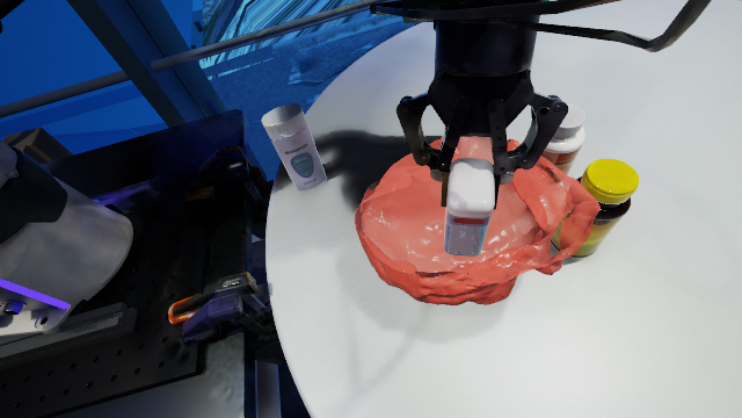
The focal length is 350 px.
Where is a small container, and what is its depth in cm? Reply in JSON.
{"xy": [474, 195], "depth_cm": 30.3}
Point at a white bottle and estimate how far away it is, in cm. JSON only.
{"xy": [297, 159], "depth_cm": 42.8}
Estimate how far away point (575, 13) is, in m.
0.63
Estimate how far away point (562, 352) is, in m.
0.32
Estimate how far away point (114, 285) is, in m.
0.43
